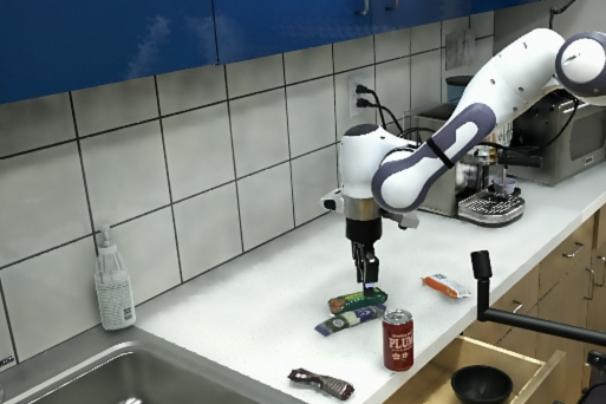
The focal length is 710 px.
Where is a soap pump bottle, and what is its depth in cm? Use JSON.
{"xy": [124, 315], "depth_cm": 147.1}
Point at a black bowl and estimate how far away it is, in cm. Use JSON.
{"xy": [494, 393], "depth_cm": 145.2}
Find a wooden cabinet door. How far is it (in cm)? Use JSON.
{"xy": [571, 288], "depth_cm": 216.9}
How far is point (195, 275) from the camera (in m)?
1.707
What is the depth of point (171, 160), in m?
1.592
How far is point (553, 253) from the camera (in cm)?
198.6
